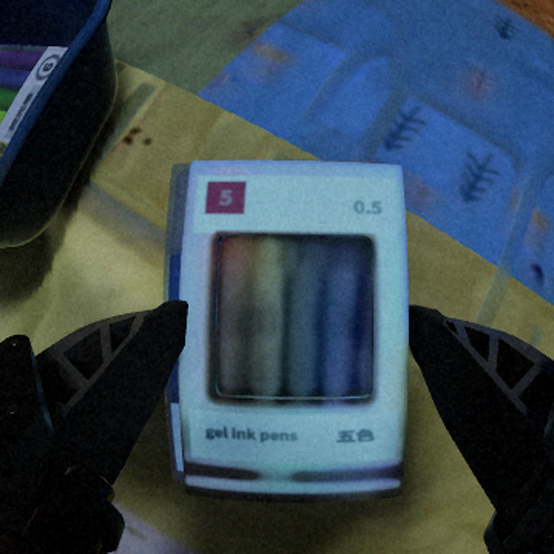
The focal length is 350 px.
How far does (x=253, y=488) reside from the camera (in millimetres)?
108

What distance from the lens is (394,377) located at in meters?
0.109

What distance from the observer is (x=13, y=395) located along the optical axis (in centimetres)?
4.6

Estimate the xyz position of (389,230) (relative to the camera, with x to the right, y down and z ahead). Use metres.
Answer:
(0.038, -0.015, 0.114)

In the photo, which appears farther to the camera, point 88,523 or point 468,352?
point 468,352

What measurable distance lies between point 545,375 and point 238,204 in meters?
0.104

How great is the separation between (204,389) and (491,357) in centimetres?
8.7

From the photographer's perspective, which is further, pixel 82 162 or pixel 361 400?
pixel 82 162

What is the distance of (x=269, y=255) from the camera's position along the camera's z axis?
0.118 meters

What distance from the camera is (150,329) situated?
0.091 meters

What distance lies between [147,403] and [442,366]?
81mm

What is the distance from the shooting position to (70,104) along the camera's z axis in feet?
0.417

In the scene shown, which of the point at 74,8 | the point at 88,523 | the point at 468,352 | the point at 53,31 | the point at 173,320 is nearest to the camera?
the point at 88,523

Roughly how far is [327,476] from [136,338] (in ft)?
0.254

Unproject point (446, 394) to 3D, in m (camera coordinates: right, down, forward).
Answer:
(0.044, 0.032, 0.083)

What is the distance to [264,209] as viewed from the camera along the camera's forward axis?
0.384 feet

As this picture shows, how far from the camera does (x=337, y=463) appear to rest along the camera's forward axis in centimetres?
10.7

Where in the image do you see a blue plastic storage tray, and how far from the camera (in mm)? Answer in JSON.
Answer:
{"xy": [27, 202], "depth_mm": 130}
